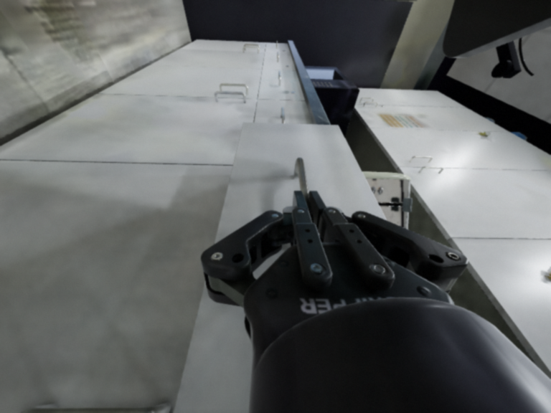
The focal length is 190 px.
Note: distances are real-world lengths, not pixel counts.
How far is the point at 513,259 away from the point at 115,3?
1.777 metres

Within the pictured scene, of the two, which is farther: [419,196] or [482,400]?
[419,196]

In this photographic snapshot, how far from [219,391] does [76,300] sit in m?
0.231

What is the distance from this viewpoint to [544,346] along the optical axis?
43.8 centimetres

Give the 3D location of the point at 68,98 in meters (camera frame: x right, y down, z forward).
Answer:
(-0.684, -0.357, 0.618)

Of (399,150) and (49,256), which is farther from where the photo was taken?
(399,150)

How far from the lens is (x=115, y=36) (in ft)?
2.613

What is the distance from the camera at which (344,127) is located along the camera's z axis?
1.235 m

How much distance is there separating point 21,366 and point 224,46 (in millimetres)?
1762

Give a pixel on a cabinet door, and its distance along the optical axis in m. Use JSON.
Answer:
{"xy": [468, 215], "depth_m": 0.708}

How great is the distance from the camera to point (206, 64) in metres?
0.974

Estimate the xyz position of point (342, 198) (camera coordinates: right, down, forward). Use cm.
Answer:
(7.6, -0.9, 21.2)

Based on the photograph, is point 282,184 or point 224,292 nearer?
point 224,292

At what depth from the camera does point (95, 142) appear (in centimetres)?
44.6

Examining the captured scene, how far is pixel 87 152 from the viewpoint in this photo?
1.371ft

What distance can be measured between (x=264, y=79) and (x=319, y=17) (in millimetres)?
1154

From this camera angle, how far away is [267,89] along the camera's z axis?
742mm

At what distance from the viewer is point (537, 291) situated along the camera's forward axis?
52.4 centimetres
